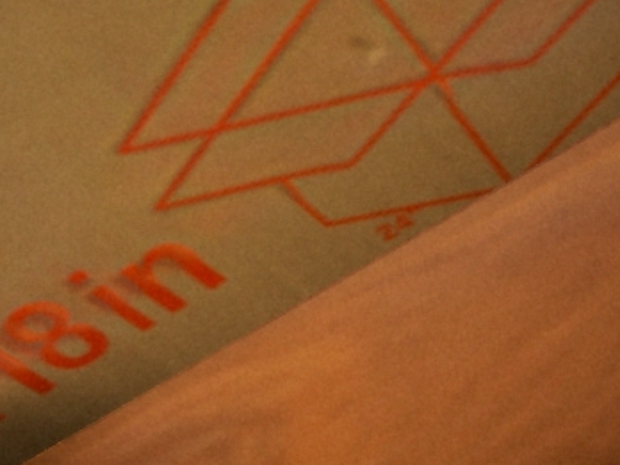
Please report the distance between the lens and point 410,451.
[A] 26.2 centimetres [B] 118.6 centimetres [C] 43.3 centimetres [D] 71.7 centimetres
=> [A]
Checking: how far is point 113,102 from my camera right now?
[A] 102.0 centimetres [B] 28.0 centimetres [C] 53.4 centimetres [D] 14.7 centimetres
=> [B]
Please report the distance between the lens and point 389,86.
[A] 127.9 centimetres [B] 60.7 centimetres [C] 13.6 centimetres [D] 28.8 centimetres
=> [D]
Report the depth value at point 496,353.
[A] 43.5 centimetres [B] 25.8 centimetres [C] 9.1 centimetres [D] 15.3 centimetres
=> [B]
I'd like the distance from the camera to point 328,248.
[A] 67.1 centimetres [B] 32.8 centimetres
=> [B]
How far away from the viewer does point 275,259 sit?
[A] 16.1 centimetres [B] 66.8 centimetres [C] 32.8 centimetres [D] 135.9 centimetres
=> [C]
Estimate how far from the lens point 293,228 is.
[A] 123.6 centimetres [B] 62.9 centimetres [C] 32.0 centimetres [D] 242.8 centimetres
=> [C]
